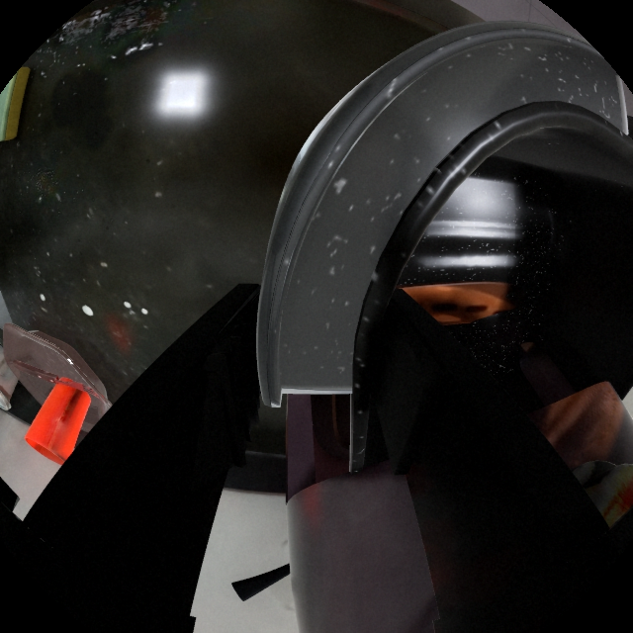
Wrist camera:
(1) In the image seen by the wrist camera, must the arm shift upward or downward to aim at the orange cup near (54, 436)?
Solution: Down.
(2) Along the approach direction, how far must the gripper still advance to reach the orange cup near (54, 436) (mm)? Spell it out.
Solution: Forty-four millimetres.
(3) Right or left: which way to slide the gripper toward the orange cup near (54, 436)?
Solution: Left.
